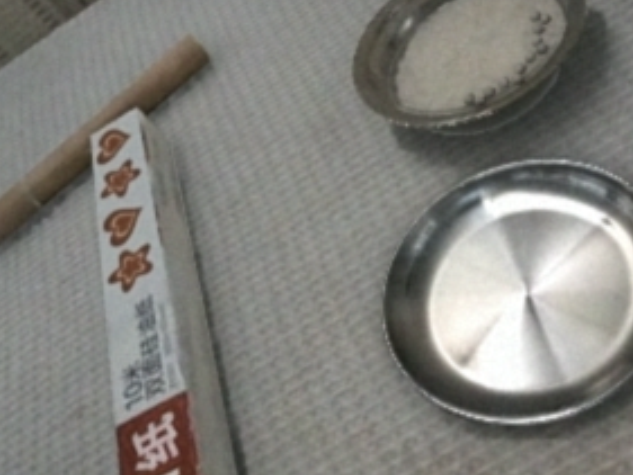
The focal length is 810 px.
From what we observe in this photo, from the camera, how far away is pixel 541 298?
38.2 cm

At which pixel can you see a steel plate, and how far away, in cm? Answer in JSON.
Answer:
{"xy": [577, 271], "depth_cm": 38.1}

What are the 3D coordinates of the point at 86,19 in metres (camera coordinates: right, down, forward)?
(-0.223, -0.213, 0.771)

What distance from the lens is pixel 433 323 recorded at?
403 millimetres

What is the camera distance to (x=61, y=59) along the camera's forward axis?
0.749 metres

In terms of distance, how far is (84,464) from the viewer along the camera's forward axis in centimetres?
46.4

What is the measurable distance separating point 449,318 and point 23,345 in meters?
0.301

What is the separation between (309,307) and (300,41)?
0.229 meters

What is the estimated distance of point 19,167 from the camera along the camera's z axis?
67.7 cm

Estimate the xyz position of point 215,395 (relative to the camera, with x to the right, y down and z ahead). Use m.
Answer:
(-0.053, 0.082, 0.434)

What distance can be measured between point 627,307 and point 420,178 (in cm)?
14.3

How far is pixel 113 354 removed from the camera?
0.439 m

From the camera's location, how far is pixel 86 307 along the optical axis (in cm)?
53.8

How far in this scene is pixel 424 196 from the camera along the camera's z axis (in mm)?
451
